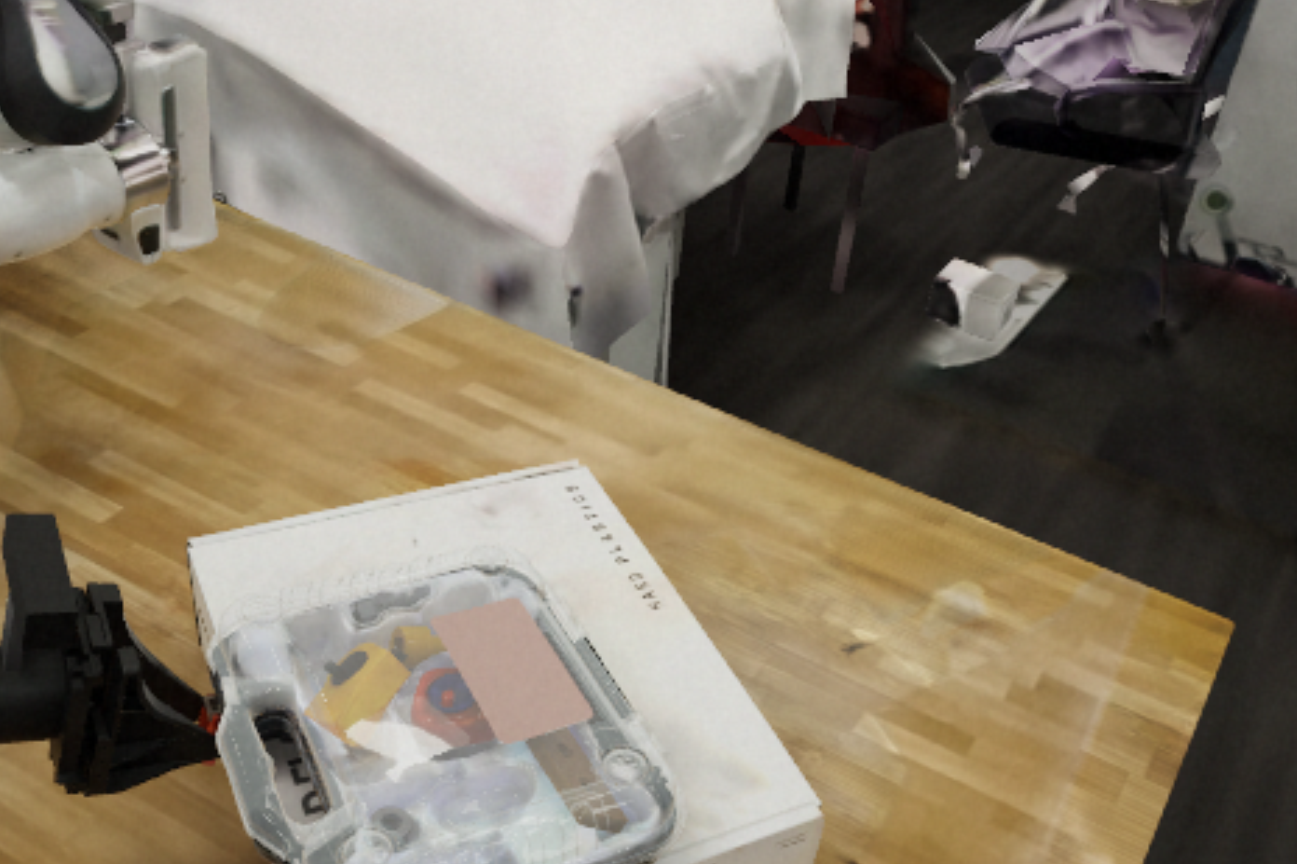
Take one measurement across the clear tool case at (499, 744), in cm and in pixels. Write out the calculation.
Actual size ~ 24.9 cm
Edges: (237, 803), (642, 713)
Size in pixels = sqrt((642 - 237)**2 + (803 - 713)**2) = 415 px
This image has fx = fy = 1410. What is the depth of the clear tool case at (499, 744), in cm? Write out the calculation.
Depth = focal length * actual size / size in pixels = 1410 * 24.9 / 415 = 84.6 cm
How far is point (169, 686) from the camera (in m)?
0.901
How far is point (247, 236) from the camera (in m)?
1.689
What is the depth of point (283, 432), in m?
1.389
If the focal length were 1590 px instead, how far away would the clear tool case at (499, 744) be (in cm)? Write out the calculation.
Depth = focal length * actual size / size in pixels = 1590 * 24.9 / 415 = 95.4 cm
